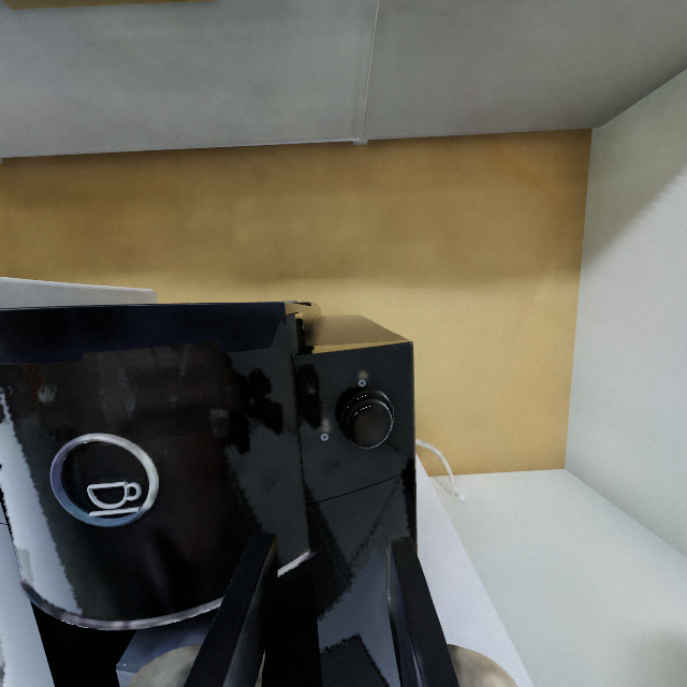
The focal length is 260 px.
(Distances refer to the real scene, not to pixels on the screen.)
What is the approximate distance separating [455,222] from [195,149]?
603mm

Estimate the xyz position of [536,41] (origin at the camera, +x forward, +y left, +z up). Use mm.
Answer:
(357, -268, 420)

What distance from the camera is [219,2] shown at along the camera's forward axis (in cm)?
29.1

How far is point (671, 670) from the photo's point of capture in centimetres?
31.8

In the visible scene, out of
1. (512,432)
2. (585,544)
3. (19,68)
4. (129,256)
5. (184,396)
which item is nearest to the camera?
(184,396)

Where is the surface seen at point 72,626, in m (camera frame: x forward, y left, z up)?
(0.156, 0.165, -0.172)

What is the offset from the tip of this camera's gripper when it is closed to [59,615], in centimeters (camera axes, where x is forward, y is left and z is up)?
(3.6, 12.4, -5.5)

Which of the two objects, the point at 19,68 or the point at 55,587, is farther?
the point at 19,68

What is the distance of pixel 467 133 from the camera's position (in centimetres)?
55.0

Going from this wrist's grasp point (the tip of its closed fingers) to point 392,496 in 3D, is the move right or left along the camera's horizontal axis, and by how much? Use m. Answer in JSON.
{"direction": "right", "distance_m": 0.032}

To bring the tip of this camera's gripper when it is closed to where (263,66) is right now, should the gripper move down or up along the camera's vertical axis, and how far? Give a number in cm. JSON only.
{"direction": "up", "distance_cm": 46.7}

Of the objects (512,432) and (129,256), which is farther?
(512,432)

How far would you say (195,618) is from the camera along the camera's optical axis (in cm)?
13.9

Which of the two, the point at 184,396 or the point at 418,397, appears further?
the point at 418,397

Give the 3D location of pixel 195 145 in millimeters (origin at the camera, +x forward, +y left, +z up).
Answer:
(538, 310, 415)

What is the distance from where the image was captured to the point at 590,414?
61.0 centimetres

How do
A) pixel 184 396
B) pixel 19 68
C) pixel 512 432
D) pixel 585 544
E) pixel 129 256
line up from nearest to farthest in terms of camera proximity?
pixel 184 396 → pixel 19 68 → pixel 585 544 → pixel 129 256 → pixel 512 432

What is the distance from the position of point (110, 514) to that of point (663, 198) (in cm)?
81.5

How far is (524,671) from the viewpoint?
0.23 meters

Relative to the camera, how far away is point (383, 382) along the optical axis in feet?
0.46

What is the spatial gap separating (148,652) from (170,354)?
152mm

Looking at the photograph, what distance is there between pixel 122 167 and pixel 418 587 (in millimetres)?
843

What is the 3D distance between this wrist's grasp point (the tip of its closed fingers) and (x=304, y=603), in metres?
0.22

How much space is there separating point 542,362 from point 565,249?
0.27 metres

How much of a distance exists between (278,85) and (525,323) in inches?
27.35

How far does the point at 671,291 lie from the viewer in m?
0.45

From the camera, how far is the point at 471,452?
26.83 inches
